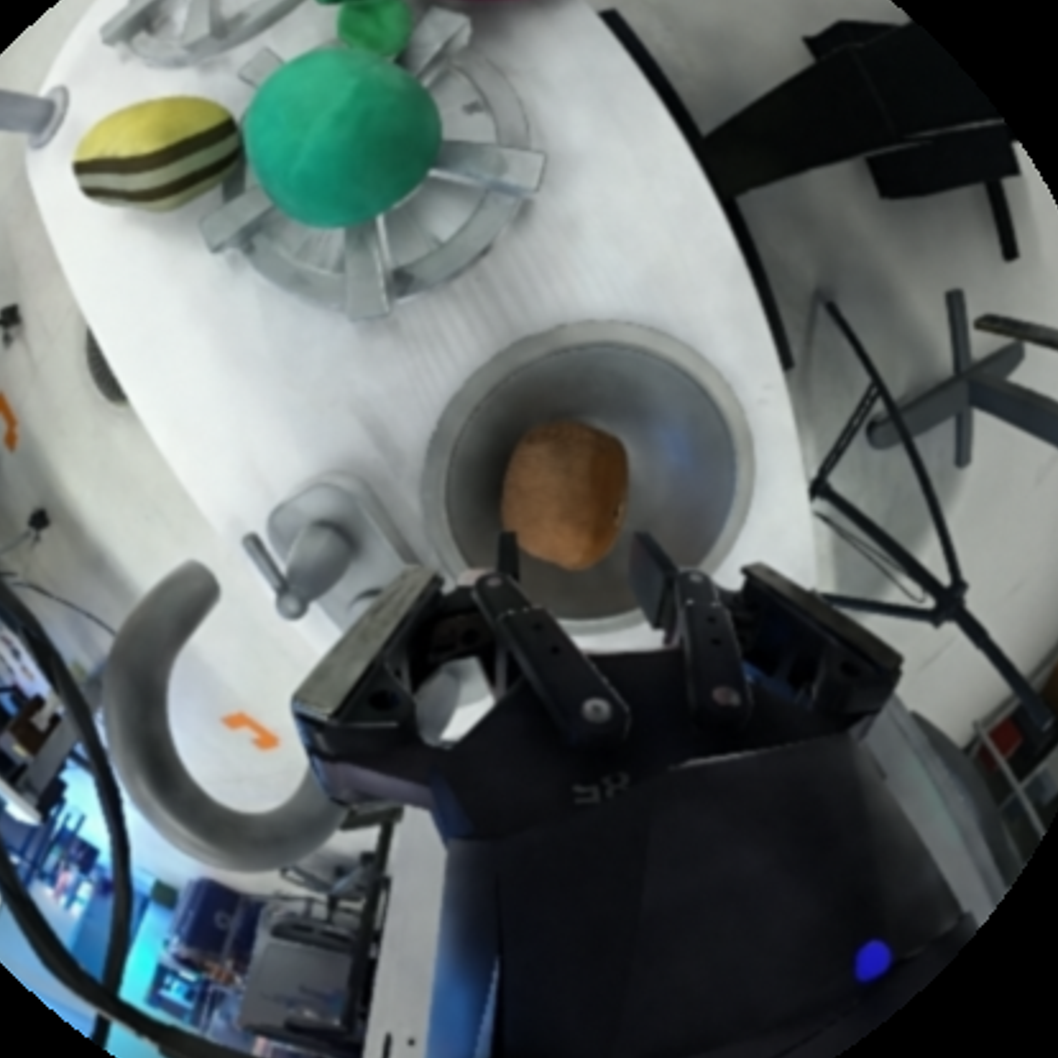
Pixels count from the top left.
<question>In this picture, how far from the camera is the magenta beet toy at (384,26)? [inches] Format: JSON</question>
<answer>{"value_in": 3.7}</answer>
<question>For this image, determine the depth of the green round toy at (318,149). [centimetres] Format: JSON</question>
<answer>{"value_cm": 8.7}</answer>
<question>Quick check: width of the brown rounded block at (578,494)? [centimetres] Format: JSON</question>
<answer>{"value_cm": 6.4}</answer>
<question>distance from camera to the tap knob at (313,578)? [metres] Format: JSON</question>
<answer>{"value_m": 0.176}</answer>
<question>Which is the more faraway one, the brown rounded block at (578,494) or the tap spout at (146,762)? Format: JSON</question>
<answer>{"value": "brown rounded block"}</answer>
